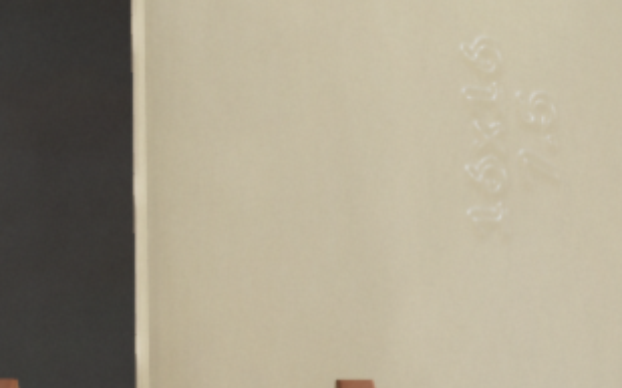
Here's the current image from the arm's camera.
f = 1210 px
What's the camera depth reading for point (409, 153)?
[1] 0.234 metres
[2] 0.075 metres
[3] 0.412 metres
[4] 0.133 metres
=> 1
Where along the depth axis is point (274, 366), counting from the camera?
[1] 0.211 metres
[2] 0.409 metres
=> 1
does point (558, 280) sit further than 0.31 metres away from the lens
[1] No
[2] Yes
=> 1
